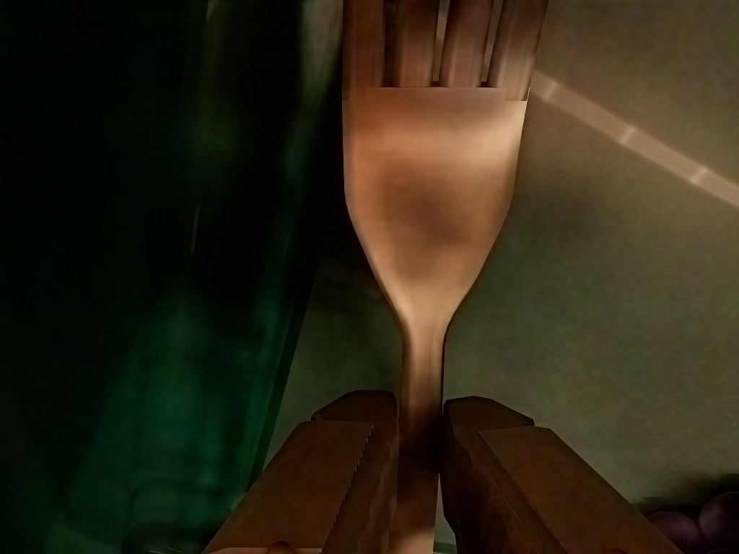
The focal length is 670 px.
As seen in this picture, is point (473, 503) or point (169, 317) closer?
point (473, 503)

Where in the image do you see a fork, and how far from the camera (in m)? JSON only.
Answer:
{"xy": [431, 156], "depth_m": 0.094}

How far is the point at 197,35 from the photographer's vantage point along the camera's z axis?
108 mm

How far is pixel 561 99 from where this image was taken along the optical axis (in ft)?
0.379

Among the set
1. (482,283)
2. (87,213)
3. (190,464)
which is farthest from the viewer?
(190,464)

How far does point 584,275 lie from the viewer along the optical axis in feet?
0.450

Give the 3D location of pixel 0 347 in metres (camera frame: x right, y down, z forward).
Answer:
(-0.038, 0.007, 0.068)

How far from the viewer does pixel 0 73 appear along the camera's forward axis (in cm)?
5.5

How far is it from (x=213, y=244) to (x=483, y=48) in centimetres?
7.0

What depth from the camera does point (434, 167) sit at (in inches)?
3.72

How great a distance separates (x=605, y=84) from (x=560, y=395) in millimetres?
75

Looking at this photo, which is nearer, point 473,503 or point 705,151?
point 473,503

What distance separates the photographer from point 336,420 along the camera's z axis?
0.105m

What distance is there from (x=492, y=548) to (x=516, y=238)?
0.197ft

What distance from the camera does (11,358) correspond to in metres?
0.072

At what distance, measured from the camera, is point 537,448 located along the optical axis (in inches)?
3.94

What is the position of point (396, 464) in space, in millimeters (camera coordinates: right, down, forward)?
(4, 30, 108)

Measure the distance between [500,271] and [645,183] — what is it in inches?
1.25
